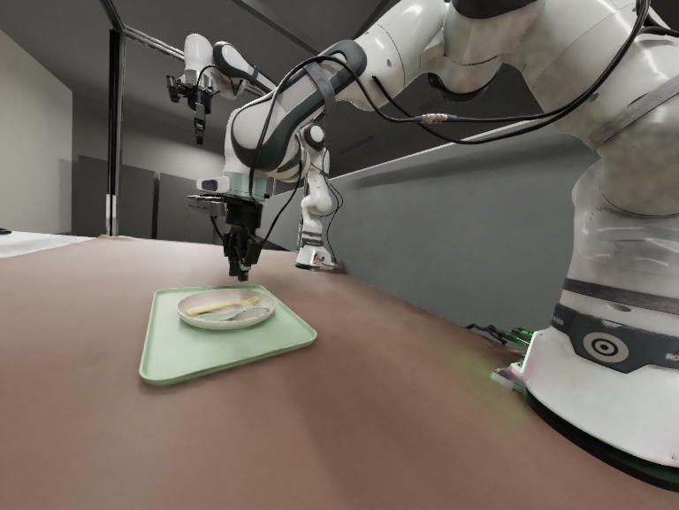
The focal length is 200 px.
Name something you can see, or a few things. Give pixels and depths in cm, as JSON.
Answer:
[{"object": "light green spoon", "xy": [228, 317], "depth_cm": 42.6}]

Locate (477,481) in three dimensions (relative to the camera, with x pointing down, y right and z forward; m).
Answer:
(0.226, 0.139, 0.203)

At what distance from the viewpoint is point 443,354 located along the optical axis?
17.19 inches

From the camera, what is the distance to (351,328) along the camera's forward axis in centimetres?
49.7

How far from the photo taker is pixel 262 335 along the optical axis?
15.72 inches

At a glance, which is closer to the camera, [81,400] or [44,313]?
[81,400]

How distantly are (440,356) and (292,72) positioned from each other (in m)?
0.58

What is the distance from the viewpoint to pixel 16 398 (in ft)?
0.71

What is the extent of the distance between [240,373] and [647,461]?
0.52 m

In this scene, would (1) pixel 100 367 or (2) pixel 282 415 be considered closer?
(2) pixel 282 415

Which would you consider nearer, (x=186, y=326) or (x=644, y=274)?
(x=644, y=274)

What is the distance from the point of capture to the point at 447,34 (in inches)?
12.65

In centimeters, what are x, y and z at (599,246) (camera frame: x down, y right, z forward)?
(-1.1, 35.0, 27.3)

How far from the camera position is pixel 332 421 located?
0.24 m

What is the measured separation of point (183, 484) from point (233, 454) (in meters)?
0.04

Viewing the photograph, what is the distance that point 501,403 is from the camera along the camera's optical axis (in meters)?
0.32

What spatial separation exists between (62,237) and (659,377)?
202.0 centimetres

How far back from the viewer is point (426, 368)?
0.38 metres
